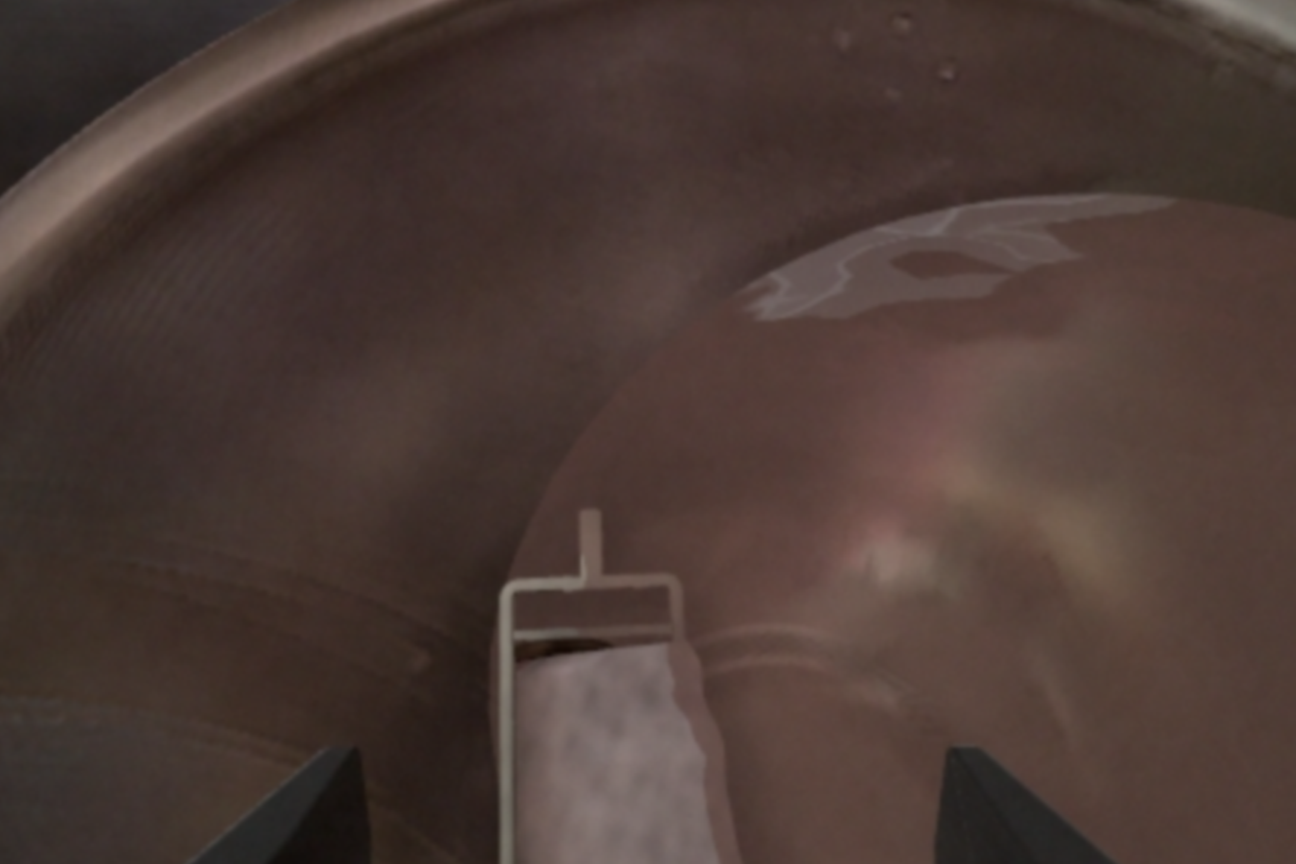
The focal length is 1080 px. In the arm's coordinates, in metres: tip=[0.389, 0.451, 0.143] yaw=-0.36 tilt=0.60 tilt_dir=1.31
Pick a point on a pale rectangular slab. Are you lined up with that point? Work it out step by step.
Pale rectangular slab: at (614, 728)
Spot straight below the gripper: (687, 698)
Gap right in the image ≈ -0.012 m
Gap up in the image ≈ -0.005 m
Image right, in the arm's axes = (cos(yaw), sin(yaw)) = (cos(-0.36), sin(-0.36)) = (0.936, -0.352)
Image up, in the arm's axes = (-sin(yaw), cos(yaw)) = (0.352, 0.936)
Move = gap right · image right + gap up · image up = -0.012 · (0.936, -0.352) + (-0.005) · (0.352, 0.936) = (-0.013, 0.000) m
New position = tip + move = (0.389, 0.451) + (-0.013, 0.000) = (0.376, 0.451) m
Distance to move = √((-0.013)² + 0.000²) = 0.013 m
Lined up (within 0.02 m)? 0.013 < 0.02, so yes
